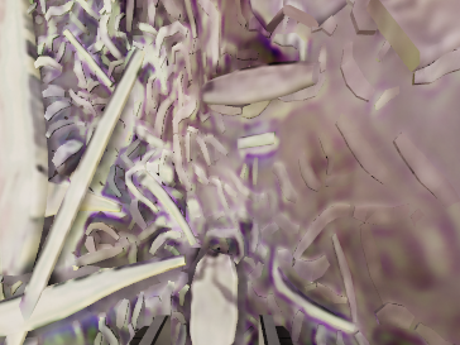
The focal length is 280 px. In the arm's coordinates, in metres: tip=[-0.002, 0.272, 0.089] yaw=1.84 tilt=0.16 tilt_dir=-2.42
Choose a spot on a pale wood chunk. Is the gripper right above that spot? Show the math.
Pale wood chunk: pixel (211, 331)
Spot straight below the gripper: (220, 319)
Offset right in the image ≈ -0.005 m
Offset up in the image ≈ -0.007 m
Image right, in the arm's axes = (cos(yaw), sin(yaw)) = (cos(1.84), sin(1.84)) = (-0.266, 0.964)
Image up, in the arm's axes = (-sin(yaw), cos(yaw)) = (-0.964, -0.266)
Move = offset right · image right + offset up · image up = -0.005 · (-0.266, 0.964) + (-0.007) · (-0.964, -0.266) = (0.008, -0.003) m
Target = tip + move = (-0.002, 0.272) + (0.008, -0.003) = (0.006, 0.269) m
Distance to move = √(0.008² + (-0.003)²) = 0.009 m
Lined up (within 0.02 m)? 0.009 < 0.02, so yes
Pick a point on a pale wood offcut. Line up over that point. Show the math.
Pale wood offcut: pixel (15, 49)
Spot straight below the gripper: (220, 319)
Offset right in the image ≈ -0.134 m
Offset up in the image ≈ 0.167 m
Image right, in the arm's axes = (cos(yaw), sin(yaw)) = (cos(1.84), sin(1.84)) = (-0.266, 0.964)
Image up, in the arm's axes = (-sin(yaw), cos(yaw)) = (-0.964, -0.266)
Move = offset right · image right + offset up · image up = -0.134 · (-0.266, 0.964) + 0.167 · (-0.964, -0.266) = (-0.125, -0.174) m
Target = tip + move = (-0.002, 0.272) + (-0.125, -0.174) = (-0.127, 0.098) m
Distance to move = √((-0.125)² + (-0.174)²) = 0.214 m
Lined up before moving (within 0.02 m)? 0.214 ≥ 0.02, so no
